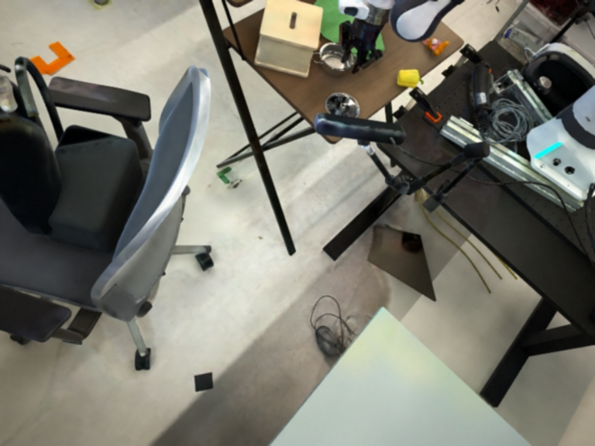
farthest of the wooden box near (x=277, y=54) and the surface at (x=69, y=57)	surface at (x=69, y=57)
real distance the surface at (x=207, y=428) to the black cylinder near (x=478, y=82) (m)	1.4
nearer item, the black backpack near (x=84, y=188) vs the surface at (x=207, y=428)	black backpack near (x=84, y=188)
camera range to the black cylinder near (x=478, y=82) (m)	1.2
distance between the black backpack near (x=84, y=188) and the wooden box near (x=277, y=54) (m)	0.6
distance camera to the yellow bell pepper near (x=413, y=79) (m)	1.2
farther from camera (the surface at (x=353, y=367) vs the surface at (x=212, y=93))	surface at (x=212, y=93)
